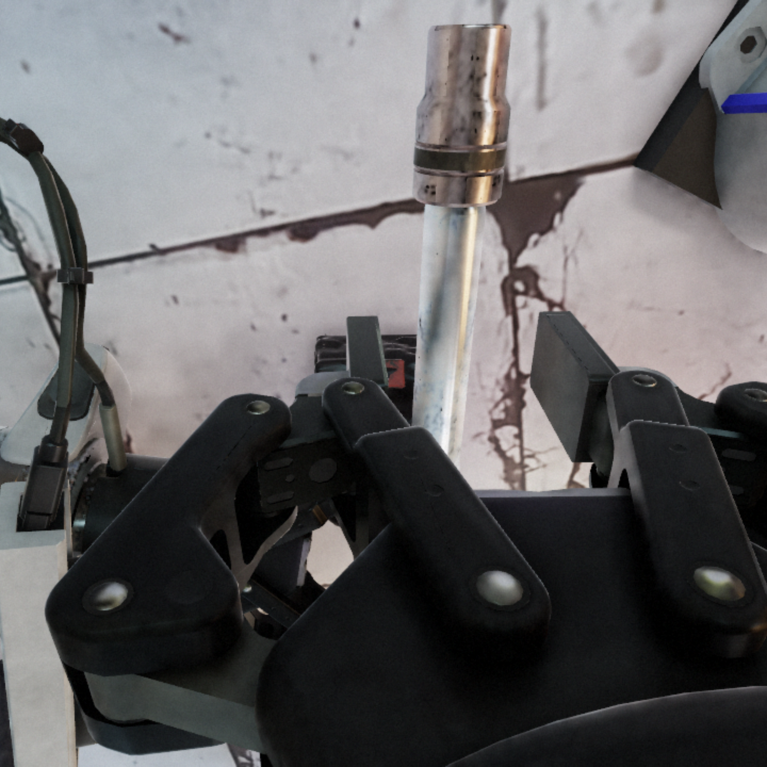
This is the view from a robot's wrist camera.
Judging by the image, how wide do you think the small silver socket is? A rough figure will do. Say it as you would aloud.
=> Two centimetres.
